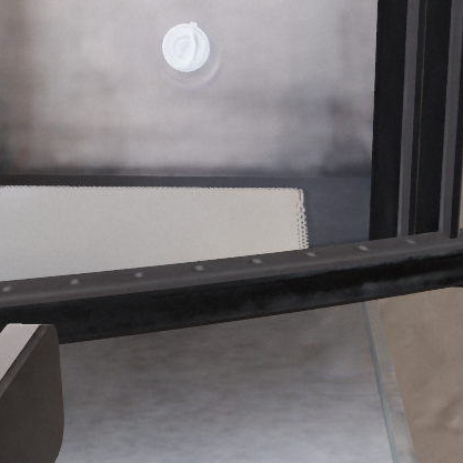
Relative to where the jaws point in the wrist view, point (x=438, y=79) is 0.7 centimetres up.
To center point (x=393, y=11) on the tool axis, the gripper moves 4.5 centimetres right and 3.8 centimetres up.
Right now, point (x=150, y=323) is 23.1 centimetres from the gripper tips.
To line up with point (x=438, y=79), the gripper must shift right.
Along the tool axis, point (x=438, y=79) sits beyond the tool tip by 31.3 centimetres.
Judging by eye, point (x=393, y=11) is 45.0 centimetres from the camera.
